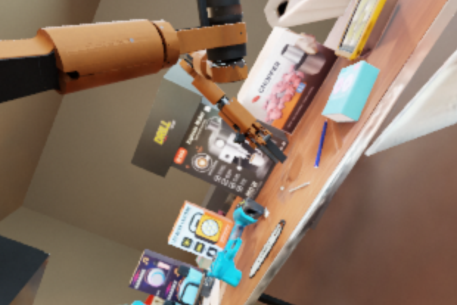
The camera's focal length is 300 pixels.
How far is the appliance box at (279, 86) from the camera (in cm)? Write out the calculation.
Real size ≈ 30.8 cm
Endpoints: (259, 120), (311, 35)
Apparent size = sqrt((311 - 259)^2 + (120 - 35)^2) = 100 px
Distance from the camera = focal length * real size / apparent size = 300 * 30.8 / 100 = 92.4 cm
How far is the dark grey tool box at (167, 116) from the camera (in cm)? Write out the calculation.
Real size ≈ 12.9 cm
Endpoints: (150, 109), (188, 126)
Apparent size = sqrt((188 - 150)^2 + (126 - 109)^2) = 42 px
Distance from the camera = focal length * real size / apparent size = 300 * 12.9 / 42 = 92.1 cm
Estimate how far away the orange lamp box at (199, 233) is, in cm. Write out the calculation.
Real size ≈ 16.8 cm
Endpoints: (192, 251), (209, 210)
Apparent size = sqrt((209 - 192)^2 + (251 - 210)^2) = 44 px
Distance from the camera = focal length * real size / apparent size = 300 * 16.8 / 44 = 114.5 cm
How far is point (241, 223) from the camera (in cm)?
96.0
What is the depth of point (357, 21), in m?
0.801
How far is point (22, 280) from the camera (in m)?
0.377
